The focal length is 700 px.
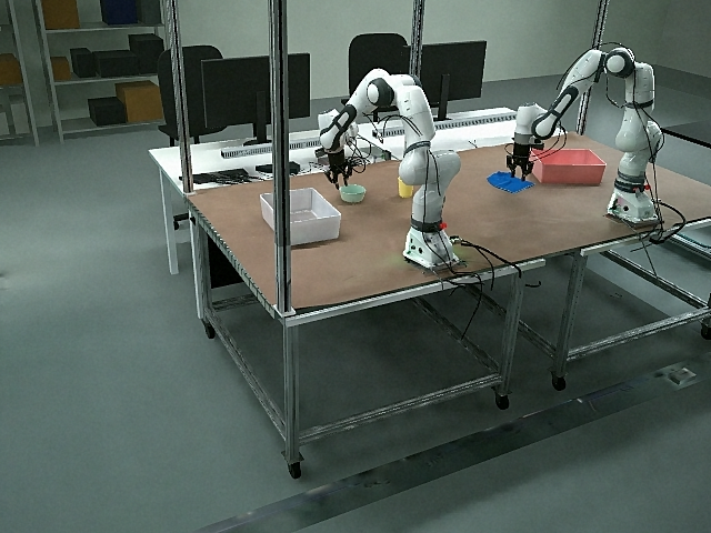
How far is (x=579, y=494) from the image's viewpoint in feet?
8.674

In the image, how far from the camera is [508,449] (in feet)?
9.361

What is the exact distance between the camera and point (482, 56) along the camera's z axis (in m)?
4.364

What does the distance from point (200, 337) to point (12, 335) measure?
3.014 ft

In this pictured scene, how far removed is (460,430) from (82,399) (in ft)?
5.353

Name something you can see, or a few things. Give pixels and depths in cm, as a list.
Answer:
- blue cloth [498,181]: 345.3 cm
- light green bowl [350,191]: 324.5 cm

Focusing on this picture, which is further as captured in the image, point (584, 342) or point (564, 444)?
point (584, 342)

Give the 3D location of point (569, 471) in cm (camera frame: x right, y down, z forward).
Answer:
(83.7, 80.2, 275.2)

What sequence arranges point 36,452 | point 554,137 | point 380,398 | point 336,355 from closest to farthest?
point 36,452 → point 380,398 → point 336,355 → point 554,137

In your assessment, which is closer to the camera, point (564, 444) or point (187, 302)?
point (564, 444)

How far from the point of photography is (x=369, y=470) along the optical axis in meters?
2.724

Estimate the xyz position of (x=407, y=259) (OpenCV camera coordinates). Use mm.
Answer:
(197, -27, 2677)

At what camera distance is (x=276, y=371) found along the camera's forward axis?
3.276 meters

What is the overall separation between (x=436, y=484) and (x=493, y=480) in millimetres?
227

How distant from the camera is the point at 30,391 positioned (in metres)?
3.092

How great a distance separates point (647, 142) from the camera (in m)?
2.949

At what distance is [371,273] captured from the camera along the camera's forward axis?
257.7 cm

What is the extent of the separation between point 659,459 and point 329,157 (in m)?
1.841
